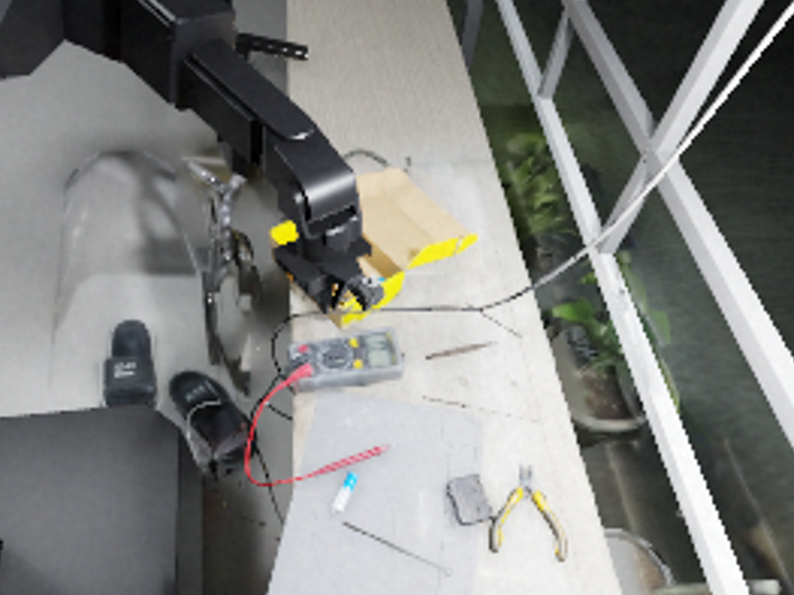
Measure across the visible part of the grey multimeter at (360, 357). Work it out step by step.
Real size ≈ 13.7 cm
Opposite edges: (302, 362), (404, 355)
Size in pixels = √((404 - 302)² + (362 - 355)²) = 102 px
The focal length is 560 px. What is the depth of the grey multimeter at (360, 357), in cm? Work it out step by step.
Depth = focal length × real size / size in pixels = 560 × 13.7 / 102 = 75.2 cm
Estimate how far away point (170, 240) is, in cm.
159.9
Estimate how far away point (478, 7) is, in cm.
176.4
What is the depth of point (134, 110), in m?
1.884
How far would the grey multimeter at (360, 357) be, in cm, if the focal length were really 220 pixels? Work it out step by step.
Depth = focal length × real size / size in pixels = 220 × 13.7 / 102 = 29.5 cm
